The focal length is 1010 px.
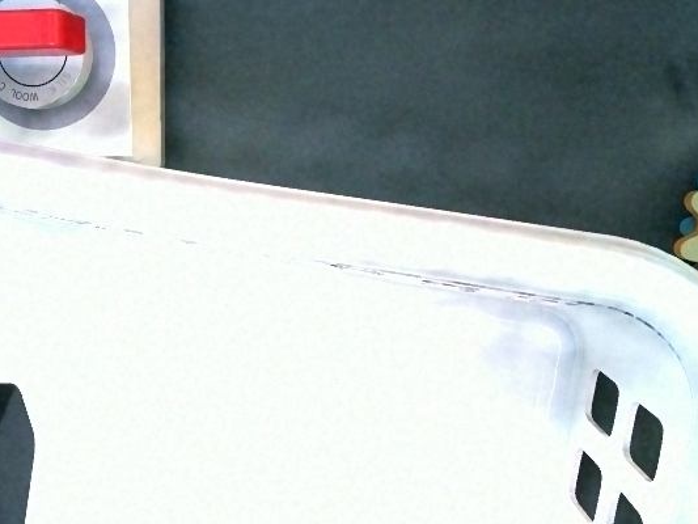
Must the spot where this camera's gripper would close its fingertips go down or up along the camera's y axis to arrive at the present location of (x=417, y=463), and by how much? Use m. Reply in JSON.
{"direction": "down", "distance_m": 0.052}

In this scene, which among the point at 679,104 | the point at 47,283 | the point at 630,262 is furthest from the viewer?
the point at 47,283

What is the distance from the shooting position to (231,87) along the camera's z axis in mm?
340

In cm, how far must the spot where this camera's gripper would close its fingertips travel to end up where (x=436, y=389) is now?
23.3

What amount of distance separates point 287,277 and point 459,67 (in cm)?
8.9

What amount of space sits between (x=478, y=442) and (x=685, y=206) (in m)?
0.101

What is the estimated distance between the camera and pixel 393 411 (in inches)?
13.32

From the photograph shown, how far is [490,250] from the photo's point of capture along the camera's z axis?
22.3 centimetres

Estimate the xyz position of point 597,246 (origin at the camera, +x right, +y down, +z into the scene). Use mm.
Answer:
(55, -3, 224)

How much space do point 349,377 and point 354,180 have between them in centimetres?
6.6

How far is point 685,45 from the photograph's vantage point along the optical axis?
1.064 ft

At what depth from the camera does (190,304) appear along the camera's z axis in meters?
0.342

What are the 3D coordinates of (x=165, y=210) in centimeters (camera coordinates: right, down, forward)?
(-4.2, -1.2, 22.8)

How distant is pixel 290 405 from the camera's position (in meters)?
0.341

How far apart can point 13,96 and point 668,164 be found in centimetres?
20.9

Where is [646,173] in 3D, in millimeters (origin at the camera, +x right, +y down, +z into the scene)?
(96, -29, 329)

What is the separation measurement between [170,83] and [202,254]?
0.194 feet

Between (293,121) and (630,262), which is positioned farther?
(293,121)

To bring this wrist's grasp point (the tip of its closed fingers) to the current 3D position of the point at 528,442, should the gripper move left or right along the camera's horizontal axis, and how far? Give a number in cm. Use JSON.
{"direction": "right", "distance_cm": 4.9}

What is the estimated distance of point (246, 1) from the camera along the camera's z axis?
13.26 inches

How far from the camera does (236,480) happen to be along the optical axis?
34.5 cm

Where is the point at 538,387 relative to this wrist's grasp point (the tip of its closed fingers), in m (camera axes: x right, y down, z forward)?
(0.052, 0.025, 0.228)

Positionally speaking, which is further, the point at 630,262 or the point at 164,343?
the point at 164,343

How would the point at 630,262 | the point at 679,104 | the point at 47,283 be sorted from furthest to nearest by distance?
the point at 47,283, the point at 679,104, the point at 630,262

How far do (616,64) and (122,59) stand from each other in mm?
157

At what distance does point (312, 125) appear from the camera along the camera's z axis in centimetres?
33.8

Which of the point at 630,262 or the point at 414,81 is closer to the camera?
the point at 630,262
